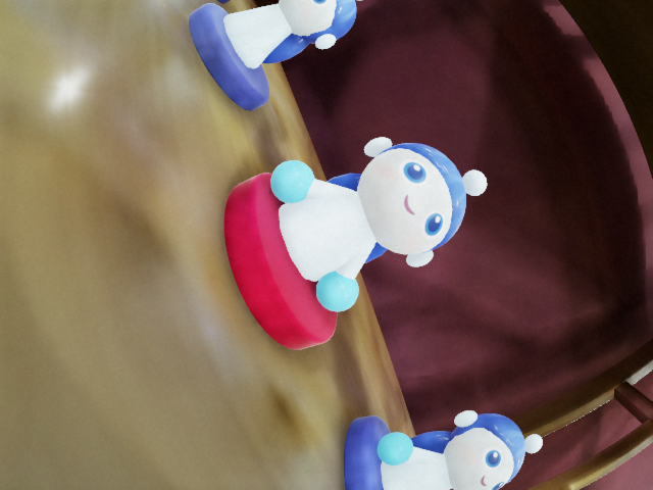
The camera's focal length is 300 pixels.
Q1. Could you figure out which of the point at x=358, y=315 and the figurine at pixel x=290, y=227 is farther away?
A1. The point at x=358, y=315

Q2. So how far away from us is the point at x=76, y=147 in this picture?
A2. 27 mm

Q3. I'd like the distance from the camera to the point at x=459, y=485.
A3. 56 mm

